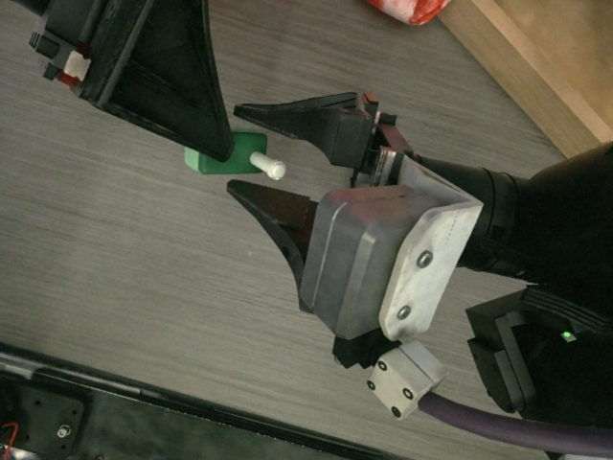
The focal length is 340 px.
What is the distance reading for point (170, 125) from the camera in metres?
0.183

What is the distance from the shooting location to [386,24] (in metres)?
0.395

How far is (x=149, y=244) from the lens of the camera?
0.389m

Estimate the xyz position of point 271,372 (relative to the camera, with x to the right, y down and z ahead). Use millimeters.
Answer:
(-40, 163, 395)

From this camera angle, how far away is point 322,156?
1.294 feet

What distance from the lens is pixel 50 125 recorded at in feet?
1.261

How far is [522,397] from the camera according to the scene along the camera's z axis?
0.173 m

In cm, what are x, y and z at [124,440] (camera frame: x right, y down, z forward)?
(-20.5, 23.7, 38.8)

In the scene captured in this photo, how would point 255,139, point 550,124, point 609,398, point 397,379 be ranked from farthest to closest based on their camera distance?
point 550,124 > point 255,139 > point 609,398 > point 397,379

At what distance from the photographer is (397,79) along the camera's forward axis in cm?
39.6

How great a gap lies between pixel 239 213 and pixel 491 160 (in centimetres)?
29.9

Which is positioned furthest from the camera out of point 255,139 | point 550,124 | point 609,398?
point 550,124

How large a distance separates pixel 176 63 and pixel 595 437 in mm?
210

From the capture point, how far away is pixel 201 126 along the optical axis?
194 mm

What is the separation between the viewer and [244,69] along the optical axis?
391 mm

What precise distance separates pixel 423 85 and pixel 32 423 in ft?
1.889

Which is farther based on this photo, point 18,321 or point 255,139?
point 18,321

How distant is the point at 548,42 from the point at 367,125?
0.406m

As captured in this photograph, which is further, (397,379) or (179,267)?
(179,267)

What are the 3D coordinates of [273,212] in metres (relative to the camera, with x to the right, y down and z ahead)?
(-0.021, -0.011, 0.218)

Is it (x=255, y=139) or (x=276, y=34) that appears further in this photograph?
(x=276, y=34)

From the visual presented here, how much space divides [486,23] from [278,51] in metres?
0.220

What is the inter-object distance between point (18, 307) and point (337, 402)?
1.234 feet
